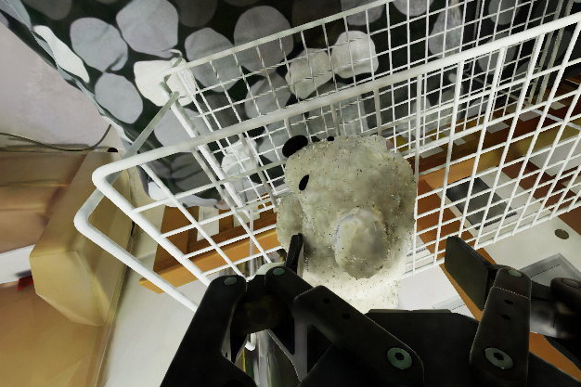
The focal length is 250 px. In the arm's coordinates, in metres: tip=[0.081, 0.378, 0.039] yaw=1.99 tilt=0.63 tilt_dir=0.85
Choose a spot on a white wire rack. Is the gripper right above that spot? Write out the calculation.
White wire rack: pixel (169, 71)
Spot straight below the gripper: (353, 208)
Offset right in the image ≈ -0.137 m
Offset up in the image ≈ 0.034 m
Image right, in the arm's axes = (cos(yaw), sin(yaw)) = (cos(1.99), sin(1.99)) = (-0.407, 0.913)
Image up, in the arm's axes = (-sin(yaw), cos(yaw)) = (-0.913, -0.407)
Move = offset right · image right + offset up · image up = -0.137 · (-0.407, 0.913) + 0.034 · (-0.913, -0.407) = (0.025, -0.139) m
Target = tip + move = (0.081, 0.378) + (0.025, -0.139) = (0.106, 0.239) m
Length of the move = √(0.025² + (-0.139)²) = 0.141 m
Lined up (within 0.02 m)? 0.141 ≥ 0.02, so no
